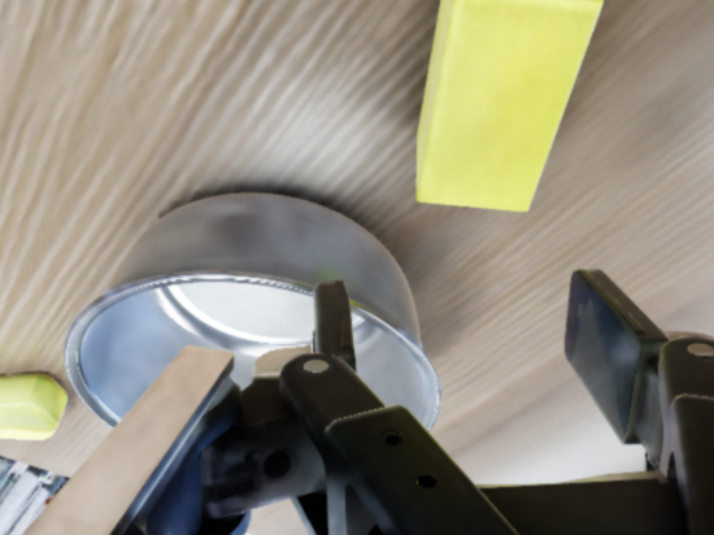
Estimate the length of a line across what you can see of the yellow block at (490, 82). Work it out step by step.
Real size ≈ 3.5 cm
Edge pixels: (428, 71), (569, 96)
Size in pixels = √((569 − 428)² + (96 − 71)²) = 143 px
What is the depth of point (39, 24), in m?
0.20
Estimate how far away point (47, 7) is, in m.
0.20
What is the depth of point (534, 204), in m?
0.23
